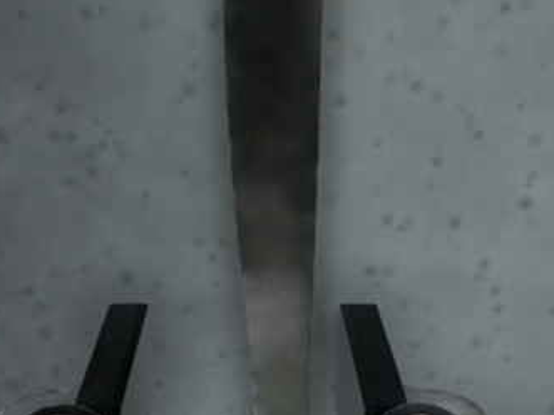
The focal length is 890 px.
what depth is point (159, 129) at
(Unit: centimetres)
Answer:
approx. 16.6 cm
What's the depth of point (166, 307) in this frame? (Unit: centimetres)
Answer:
approx. 17.8 cm
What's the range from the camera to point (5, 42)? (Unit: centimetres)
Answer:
approx. 16.1 cm
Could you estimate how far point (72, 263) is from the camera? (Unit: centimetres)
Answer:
approx. 17.5 cm
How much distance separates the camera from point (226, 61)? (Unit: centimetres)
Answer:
approx. 16.1 cm
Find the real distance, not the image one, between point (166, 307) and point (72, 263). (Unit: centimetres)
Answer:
approx. 2.1 cm
